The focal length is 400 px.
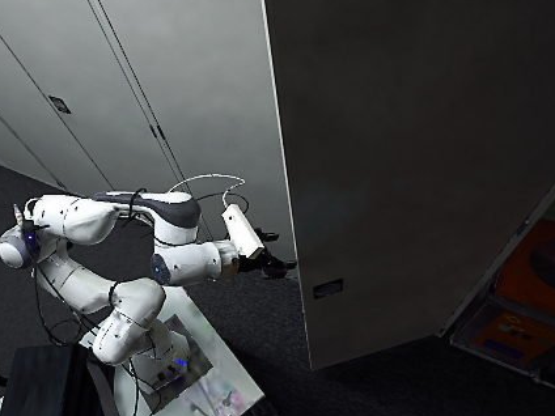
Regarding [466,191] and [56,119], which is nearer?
[466,191]

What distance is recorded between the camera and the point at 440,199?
941 mm

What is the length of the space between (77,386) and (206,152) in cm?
96.1

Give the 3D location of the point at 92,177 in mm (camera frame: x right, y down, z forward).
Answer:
(-1142, -180, 2367)

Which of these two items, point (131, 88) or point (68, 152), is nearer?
point (131, 88)

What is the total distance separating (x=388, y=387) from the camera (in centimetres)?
189.8

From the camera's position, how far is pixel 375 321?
1540mm

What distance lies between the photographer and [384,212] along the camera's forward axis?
0.910 metres

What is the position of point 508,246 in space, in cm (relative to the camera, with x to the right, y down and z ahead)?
(67.5, 12.8, 129.6)

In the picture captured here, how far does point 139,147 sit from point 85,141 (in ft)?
1.385

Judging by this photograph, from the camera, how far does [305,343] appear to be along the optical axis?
80.74 inches

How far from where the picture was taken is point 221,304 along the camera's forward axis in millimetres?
2218

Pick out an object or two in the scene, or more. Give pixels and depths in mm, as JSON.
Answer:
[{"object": "orange bin", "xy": [500, 340], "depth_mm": 1743}]

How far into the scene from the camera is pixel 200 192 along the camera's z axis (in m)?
1.896

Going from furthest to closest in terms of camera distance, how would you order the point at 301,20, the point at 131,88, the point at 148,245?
1. the point at 148,245
2. the point at 131,88
3. the point at 301,20

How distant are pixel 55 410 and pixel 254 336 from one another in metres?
1.166

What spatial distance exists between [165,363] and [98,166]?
140.0cm

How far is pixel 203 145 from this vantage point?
1563mm
